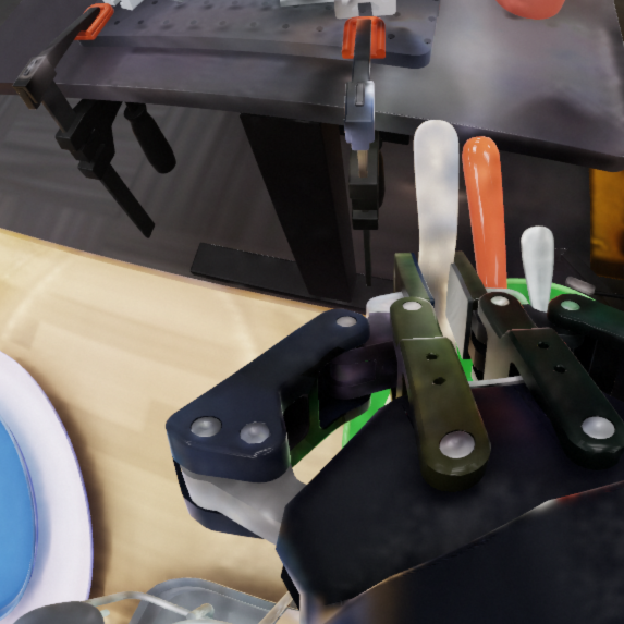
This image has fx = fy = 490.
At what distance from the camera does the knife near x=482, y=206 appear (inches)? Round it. Maybe 8 in.
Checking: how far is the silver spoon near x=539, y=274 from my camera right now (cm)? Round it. That's 21 cm.
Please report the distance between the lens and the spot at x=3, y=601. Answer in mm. That's 261 mm.
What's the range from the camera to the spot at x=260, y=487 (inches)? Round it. I'd say 3 in.
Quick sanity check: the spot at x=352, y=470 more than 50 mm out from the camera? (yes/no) Yes.
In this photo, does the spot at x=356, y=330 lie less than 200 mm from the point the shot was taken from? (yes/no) Yes.
